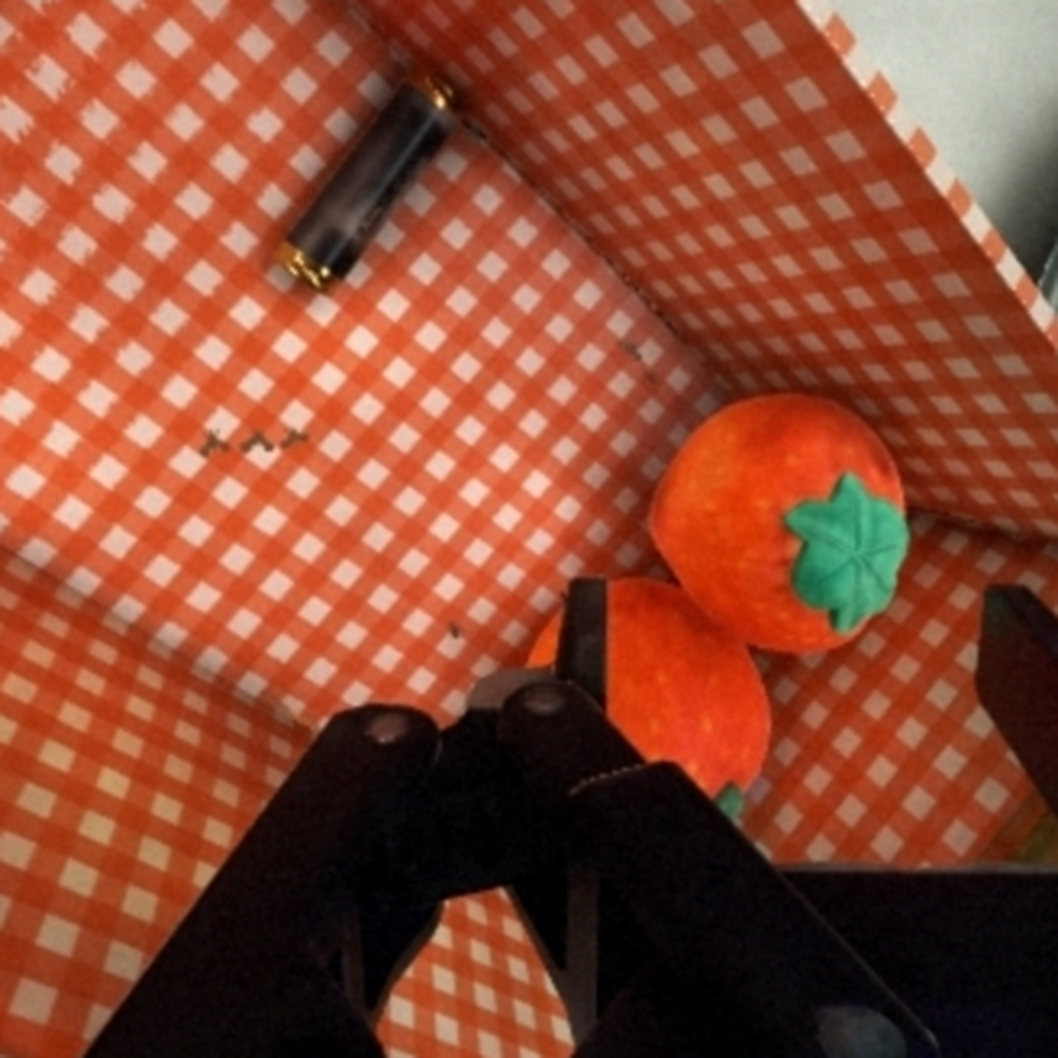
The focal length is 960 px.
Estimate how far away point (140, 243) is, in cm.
18.9
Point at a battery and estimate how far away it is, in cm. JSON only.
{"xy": [404, 143], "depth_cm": 19.1}
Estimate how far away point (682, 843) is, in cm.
8.7
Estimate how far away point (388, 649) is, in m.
0.23
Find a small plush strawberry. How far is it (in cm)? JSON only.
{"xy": [801, 504], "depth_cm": 19.1}
